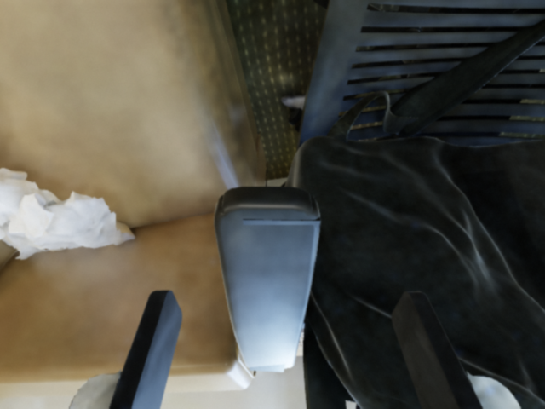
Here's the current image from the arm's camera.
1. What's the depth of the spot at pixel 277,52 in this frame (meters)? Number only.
0.662
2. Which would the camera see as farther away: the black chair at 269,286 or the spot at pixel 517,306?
spot at pixel 517,306
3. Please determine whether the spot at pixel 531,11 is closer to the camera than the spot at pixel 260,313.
nope
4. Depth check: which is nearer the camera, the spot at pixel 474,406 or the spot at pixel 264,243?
spot at pixel 474,406
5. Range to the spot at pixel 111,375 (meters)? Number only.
0.078
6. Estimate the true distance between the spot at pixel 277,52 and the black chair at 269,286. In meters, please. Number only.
0.660
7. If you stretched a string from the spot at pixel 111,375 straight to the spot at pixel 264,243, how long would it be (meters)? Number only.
0.076
